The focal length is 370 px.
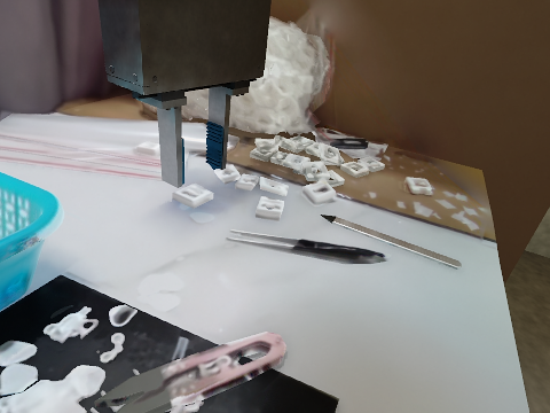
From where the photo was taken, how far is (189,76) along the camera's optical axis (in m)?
0.30

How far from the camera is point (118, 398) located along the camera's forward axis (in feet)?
0.64

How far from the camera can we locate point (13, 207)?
25.2cm

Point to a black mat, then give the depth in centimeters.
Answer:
(147, 334), 23.6 centimeters

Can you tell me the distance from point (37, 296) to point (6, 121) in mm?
347

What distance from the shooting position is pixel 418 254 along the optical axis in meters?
0.35

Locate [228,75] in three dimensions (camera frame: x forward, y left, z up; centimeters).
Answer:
(33.1, 4.1, 11.8)

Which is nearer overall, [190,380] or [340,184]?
[190,380]

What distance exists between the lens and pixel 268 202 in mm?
388

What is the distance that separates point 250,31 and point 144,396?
0.966 ft

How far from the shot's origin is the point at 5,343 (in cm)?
21.9

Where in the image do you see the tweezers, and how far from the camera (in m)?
(343, 257), 0.325 m

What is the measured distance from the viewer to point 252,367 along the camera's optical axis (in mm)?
217

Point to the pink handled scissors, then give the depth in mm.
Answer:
(201, 371), 211 mm

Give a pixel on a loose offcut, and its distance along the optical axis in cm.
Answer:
[117,312], 24.6 cm

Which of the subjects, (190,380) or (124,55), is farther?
(124,55)

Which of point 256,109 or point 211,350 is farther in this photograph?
point 256,109

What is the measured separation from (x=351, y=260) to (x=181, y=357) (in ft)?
0.54

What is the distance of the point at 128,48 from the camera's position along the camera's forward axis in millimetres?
260

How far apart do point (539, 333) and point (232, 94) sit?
5.115ft

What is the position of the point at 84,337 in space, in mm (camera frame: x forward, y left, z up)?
(229, 116, -80)
